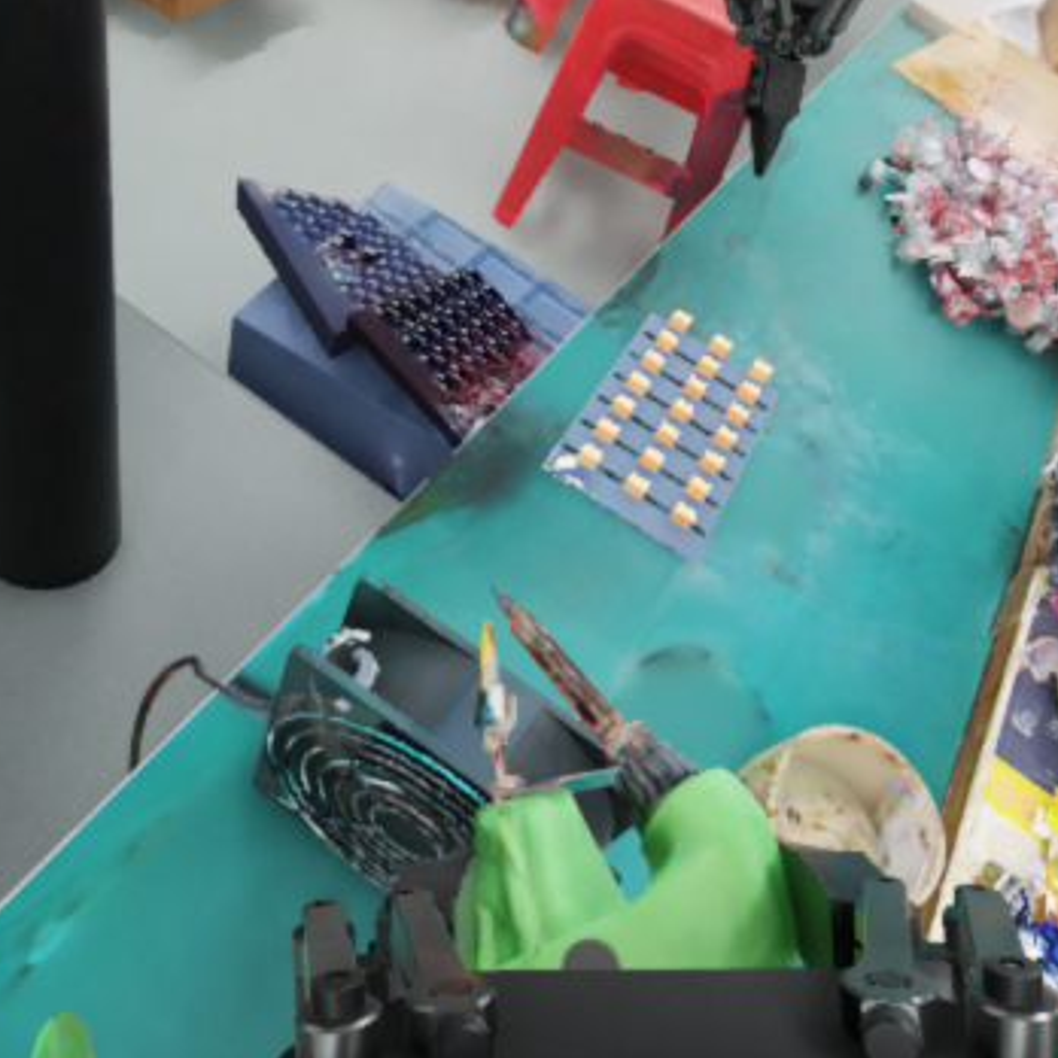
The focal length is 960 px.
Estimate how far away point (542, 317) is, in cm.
127.8
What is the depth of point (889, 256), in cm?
75.4
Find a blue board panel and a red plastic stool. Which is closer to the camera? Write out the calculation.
Blue board panel: pixel (731, 463), depth ≈ 56.1 cm
Red plastic stool: pixel (664, 34), depth ≈ 152.0 cm
Depths: 56.1 < 152.0
Closer to the camera: blue board panel
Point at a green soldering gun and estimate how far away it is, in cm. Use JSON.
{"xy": [743, 919], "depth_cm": 18.8}
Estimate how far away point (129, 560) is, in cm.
93.9
